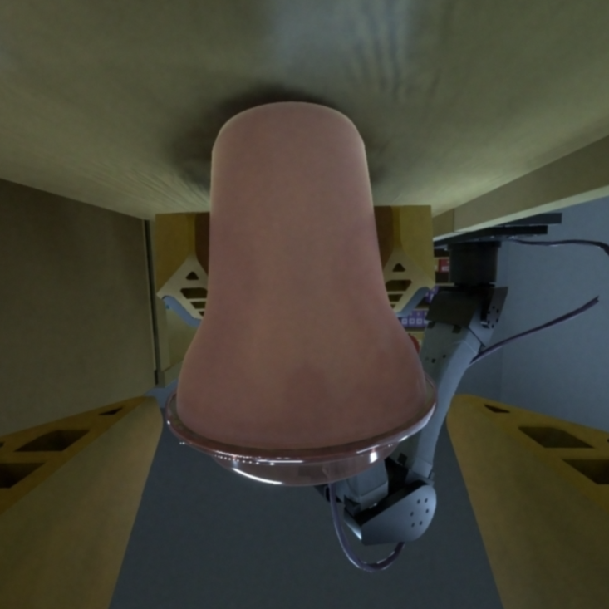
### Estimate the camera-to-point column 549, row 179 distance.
About 0.126 m.

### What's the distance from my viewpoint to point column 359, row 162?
About 0.081 m.

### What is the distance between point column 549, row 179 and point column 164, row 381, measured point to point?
About 0.297 m.

